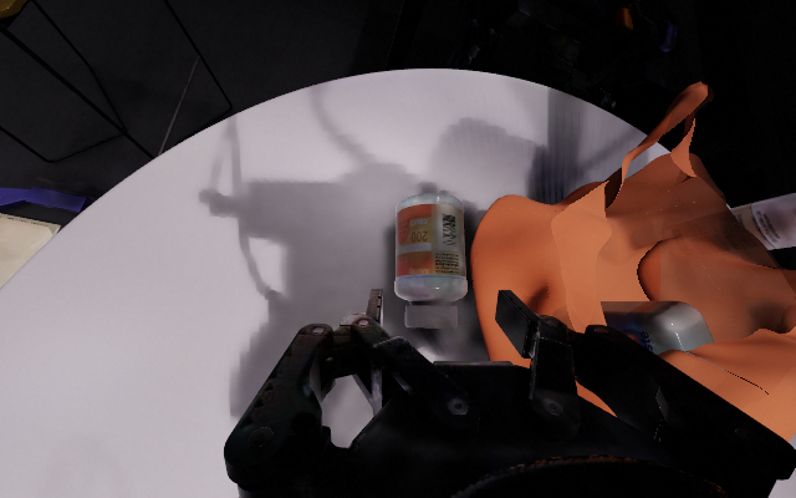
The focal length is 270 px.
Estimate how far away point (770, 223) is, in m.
0.245
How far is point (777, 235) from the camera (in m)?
0.244
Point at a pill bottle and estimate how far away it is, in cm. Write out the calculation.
Pixel: (424, 224)
Edges: (430, 193), (430, 305)
Span in the image = 305 − 193 = 112 px
Physical span ≈ 8.1 cm
Distance from the camera = focal length × physical span ÷ span in the image = 270 × 8.1 ÷ 112 = 19.5 cm
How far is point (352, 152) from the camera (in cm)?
24.9
